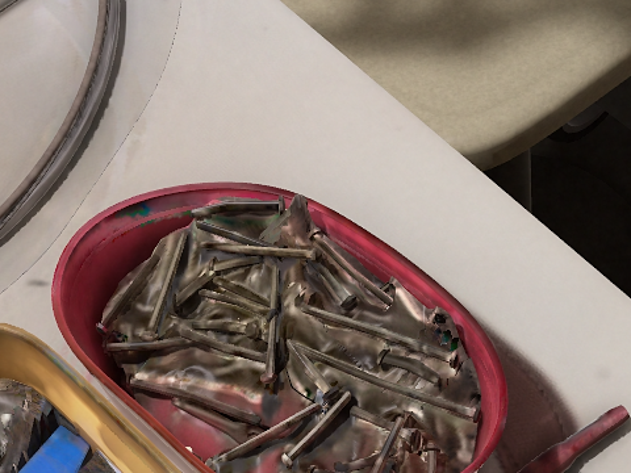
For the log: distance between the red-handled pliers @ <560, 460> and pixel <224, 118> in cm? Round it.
about 25 centimetres
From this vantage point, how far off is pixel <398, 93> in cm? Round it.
about 156 centimetres
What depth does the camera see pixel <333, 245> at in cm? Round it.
about 102 centimetres
